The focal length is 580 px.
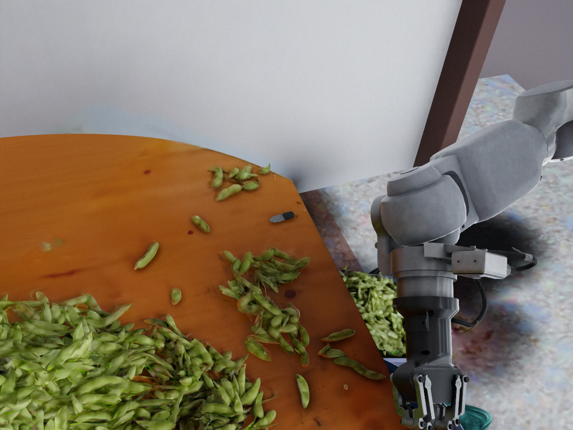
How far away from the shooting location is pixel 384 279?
1.577 meters

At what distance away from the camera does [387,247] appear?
693 mm

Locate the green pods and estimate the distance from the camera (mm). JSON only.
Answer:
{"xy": [289, 323], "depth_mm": 778}

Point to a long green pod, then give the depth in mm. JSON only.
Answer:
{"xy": [347, 362], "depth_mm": 747}

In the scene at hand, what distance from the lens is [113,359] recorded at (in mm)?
695

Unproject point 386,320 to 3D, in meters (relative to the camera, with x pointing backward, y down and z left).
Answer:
(-1.448, 0.263, -0.248)

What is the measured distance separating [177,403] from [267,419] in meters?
0.107

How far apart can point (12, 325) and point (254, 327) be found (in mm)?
305

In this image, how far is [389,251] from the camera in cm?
69.0

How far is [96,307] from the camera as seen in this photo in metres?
0.774

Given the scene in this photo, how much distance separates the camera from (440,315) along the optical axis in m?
0.621

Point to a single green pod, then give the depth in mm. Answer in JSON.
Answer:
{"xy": [148, 255], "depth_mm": 840}

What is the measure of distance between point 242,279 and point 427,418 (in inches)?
12.74

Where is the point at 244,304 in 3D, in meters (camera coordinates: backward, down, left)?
(-0.779, 0.120, 0.056)

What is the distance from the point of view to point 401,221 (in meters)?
0.646

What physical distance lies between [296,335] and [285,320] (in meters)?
0.025

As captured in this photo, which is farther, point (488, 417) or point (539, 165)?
point (488, 417)

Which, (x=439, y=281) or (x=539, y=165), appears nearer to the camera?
(x=439, y=281)

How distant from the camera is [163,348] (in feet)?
2.412

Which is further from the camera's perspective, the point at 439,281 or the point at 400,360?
the point at 400,360
